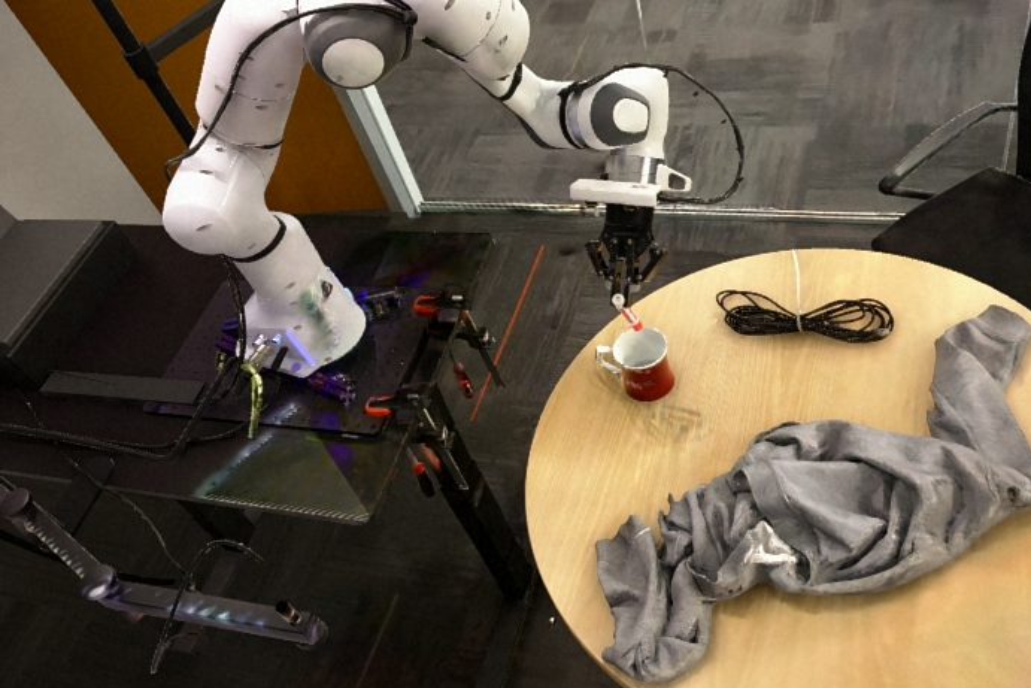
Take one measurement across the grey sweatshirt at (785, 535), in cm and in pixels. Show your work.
Actual size ≈ 69.1 cm
Edge pixels: (613, 631), (1011, 410)
Apparent size = √((1011 − 613)² + (631 − 410)²) = 455 px
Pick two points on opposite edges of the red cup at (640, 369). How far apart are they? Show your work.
Actual size ≈ 12.7 cm
Edge pixels: (622, 334), (657, 399)
Apparent size = √((657 − 622)² + (399 − 334)²) = 74 px
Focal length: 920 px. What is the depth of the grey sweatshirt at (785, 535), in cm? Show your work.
Distance from the camera = focal length × actual size ÷ apparent size = 920 × 69.1 ÷ 455 = 139.7 cm
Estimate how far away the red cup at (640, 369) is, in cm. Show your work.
Distance from the camera = focal length × actual size ÷ apparent size = 920 × 12.7 ÷ 74 = 157.9 cm
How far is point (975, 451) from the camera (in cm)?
131.9
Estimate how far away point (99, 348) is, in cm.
169.8
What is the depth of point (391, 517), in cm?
246.4
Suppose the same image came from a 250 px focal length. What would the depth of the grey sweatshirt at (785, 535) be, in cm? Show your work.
Distance from the camera = focal length × actual size ÷ apparent size = 250 × 69.1 ÷ 455 = 38.0 cm
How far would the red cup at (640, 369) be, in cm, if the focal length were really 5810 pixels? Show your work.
Distance from the camera = focal length × actual size ÷ apparent size = 5810 × 12.7 ÷ 74 = 997.1 cm
